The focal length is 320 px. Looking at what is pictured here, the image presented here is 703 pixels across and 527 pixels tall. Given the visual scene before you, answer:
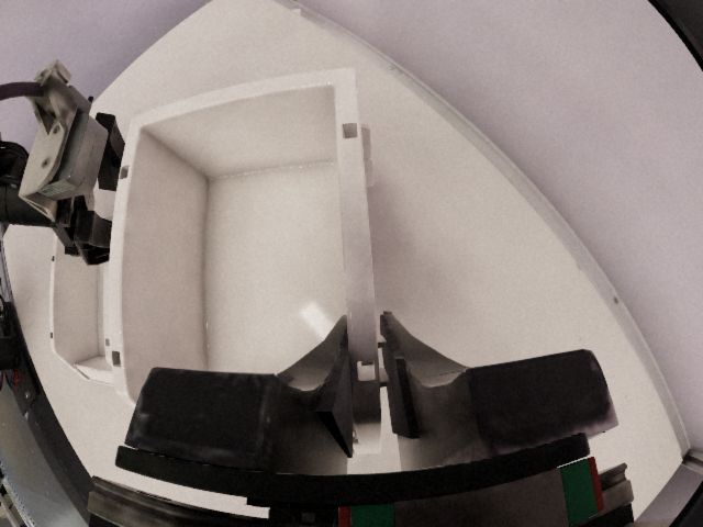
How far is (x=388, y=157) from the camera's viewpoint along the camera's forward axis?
12.34 inches

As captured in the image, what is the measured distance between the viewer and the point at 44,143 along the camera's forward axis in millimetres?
101

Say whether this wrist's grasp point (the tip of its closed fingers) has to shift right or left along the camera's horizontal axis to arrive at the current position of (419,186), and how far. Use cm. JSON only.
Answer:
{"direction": "right", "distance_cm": 6.2}

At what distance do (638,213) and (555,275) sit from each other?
0.365 ft

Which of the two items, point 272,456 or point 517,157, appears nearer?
point 272,456

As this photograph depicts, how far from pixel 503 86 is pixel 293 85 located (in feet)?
0.812

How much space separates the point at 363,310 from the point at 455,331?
0.207 m

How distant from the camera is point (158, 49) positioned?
38.0 cm

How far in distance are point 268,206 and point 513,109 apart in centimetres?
26.6

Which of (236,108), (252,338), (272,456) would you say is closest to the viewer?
(272,456)

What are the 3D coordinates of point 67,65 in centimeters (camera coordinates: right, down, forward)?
(-52.0, -36.3, 32.5)

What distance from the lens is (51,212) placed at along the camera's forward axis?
12.6 cm

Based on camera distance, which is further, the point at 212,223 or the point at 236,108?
the point at 212,223

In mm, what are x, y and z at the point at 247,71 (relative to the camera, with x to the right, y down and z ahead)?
(-137, -253, 348)

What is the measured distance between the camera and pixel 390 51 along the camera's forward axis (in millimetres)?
359

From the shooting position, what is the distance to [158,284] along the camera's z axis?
14.3cm

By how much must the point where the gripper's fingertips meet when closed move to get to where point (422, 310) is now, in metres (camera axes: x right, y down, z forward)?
(0.060, 0.022, 0.145)

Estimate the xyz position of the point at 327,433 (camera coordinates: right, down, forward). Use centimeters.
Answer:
(-0.6, 4.3, 7.1)

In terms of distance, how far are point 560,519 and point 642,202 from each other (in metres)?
0.311

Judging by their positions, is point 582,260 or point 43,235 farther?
point 43,235

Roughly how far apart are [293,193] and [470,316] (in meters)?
0.199

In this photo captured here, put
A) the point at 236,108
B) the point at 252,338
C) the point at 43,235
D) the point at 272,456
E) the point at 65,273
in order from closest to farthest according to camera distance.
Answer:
the point at 272,456 → the point at 236,108 → the point at 252,338 → the point at 65,273 → the point at 43,235

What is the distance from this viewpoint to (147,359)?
127 mm

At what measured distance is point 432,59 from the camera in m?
0.312

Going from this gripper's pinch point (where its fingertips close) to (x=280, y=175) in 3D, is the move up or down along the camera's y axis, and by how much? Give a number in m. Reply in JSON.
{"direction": "up", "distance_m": 0.079}

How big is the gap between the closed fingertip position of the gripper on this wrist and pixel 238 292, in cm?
8.8

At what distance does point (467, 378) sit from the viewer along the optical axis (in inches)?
1.38
